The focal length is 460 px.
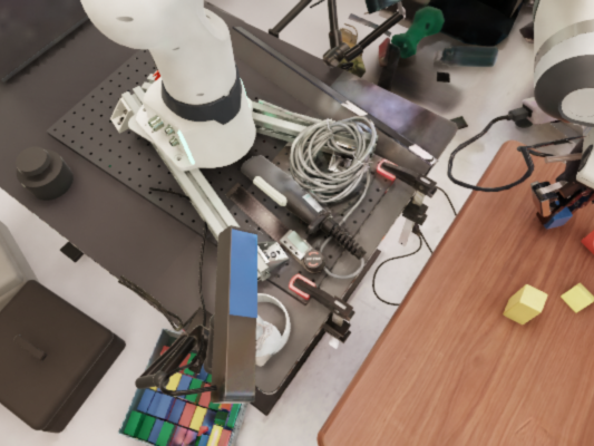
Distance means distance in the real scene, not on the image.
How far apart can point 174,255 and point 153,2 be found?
0.42 metres

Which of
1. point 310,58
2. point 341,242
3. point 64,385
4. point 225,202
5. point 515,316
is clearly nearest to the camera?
point 515,316

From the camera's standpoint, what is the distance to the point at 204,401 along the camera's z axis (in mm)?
1298

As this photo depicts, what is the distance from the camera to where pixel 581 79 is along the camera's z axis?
17.85 inches

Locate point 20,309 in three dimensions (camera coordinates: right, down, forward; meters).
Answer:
(-0.794, 0.248, 1.309)

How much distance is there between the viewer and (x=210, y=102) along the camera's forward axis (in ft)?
2.21

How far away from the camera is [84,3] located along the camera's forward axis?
0.47m

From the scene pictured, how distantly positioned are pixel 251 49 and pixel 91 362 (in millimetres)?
925

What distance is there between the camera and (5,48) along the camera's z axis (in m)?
0.91

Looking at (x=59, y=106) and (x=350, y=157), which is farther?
(x=59, y=106)

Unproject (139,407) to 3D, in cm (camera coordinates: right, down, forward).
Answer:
(-44.2, 51.9, 129.3)

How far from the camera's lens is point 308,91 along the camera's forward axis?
3.017 ft

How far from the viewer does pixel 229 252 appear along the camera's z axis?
1.503 ft

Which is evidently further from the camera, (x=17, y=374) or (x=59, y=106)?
(x=17, y=374)

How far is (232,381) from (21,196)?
63.9 centimetres

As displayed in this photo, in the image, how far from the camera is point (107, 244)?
0.78 metres

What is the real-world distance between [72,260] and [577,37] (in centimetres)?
146.0
